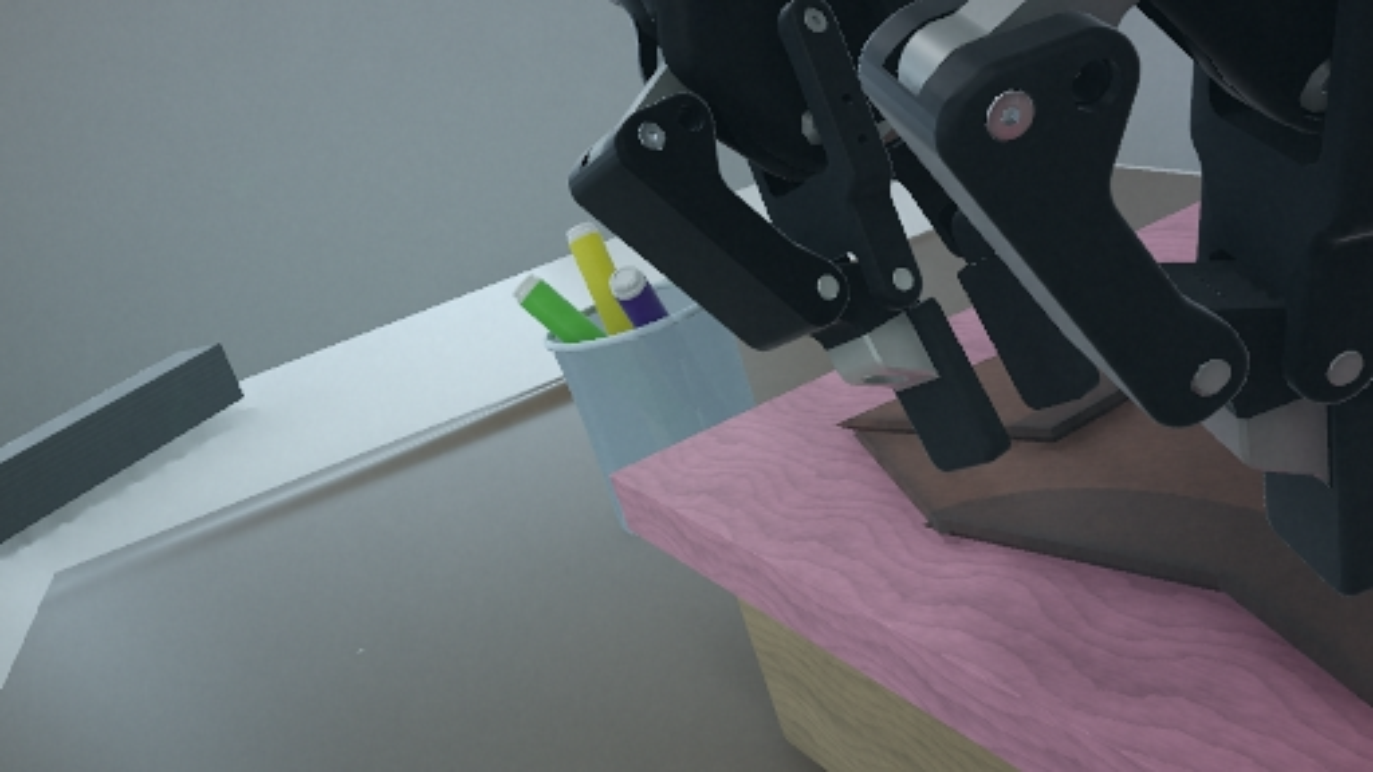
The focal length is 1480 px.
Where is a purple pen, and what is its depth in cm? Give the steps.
Pixel: (628, 290)
Endpoints: (617, 268), (652, 321)
Apparent size = sqrt((652 - 617)^2 + (321 - 268)^2) = 64 px
Actual size ≈ 2.9 cm
Distance = focal length * actual size / apparent size = 1480 * 2.9 / 64 = 67.1 cm
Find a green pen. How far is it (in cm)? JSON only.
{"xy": [540, 301], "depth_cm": 69.8}
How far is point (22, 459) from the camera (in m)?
1.112
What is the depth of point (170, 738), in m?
0.660
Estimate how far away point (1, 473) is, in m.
1.096
